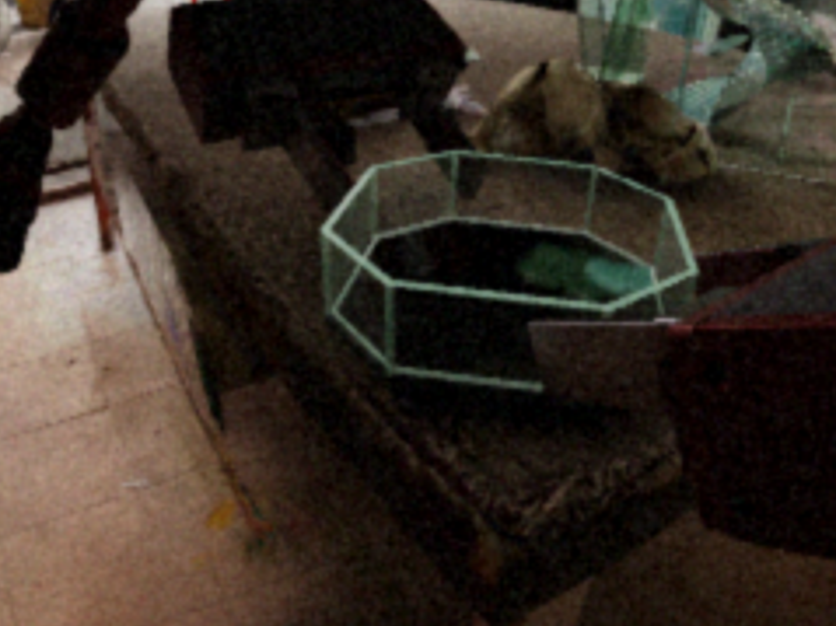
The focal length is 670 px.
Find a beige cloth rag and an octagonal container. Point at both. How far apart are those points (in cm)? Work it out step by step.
Beige cloth rag: pixel (582, 117), depth: about 43.8 cm
Octagonal container: pixel (466, 306), depth: about 21.0 cm
Offset in the image plane: about 13.6 cm
Depth offset = 43.8 - 21.0 = 22.8 cm
Total distance = sqrt(offset in the image plane^2 + depth offset^2) = sqrt(13.6^2 + 22.8^2) = 26.5 cm
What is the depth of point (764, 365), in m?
0.101
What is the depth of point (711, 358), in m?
0.109
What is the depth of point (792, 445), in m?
0.100
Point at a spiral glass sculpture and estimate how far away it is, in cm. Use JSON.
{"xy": [736, 110], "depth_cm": 48.3}
